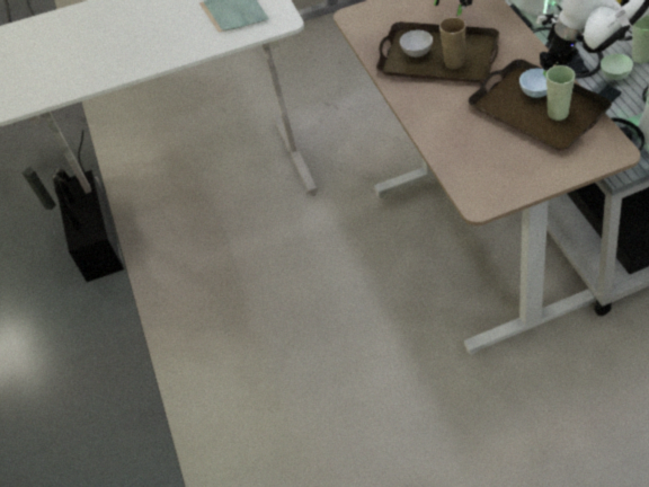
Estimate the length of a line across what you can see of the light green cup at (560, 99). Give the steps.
Actual size ≈ 17.5 cm
Edge pixels: (560, 65), (560, 120)
Size in the image = 120 − 65 = 55 px
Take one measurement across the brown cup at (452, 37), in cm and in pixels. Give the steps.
Actual size ≈ 17.1 cm
Edge pixels: (452, 17), (452, 68)
Size in the image = 68 − 17 = 51 px
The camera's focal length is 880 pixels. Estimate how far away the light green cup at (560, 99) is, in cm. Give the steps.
Distance from the camera = focal length × actual size / size in the image = 880 × 17.5 / 55 = 280.0 cm
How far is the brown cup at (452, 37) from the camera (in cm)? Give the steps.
Distance from the camera = focal length × actual size / size in the image = 880 × 17.1 / 51 = 295.1 cm
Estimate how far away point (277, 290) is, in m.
3.601
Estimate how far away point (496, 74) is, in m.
2.987
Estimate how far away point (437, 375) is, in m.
3.286
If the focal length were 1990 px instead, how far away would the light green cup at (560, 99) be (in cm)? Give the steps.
Distance from the camera = focal length × actual size / size in the image = 1990 × 17.5 / 55 = 633.2 cm
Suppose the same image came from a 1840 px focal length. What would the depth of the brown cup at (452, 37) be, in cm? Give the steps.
Distance from the camera = focal length × actual size / size in the image = 1840 × 17.1 / 51 = 616.9 cm
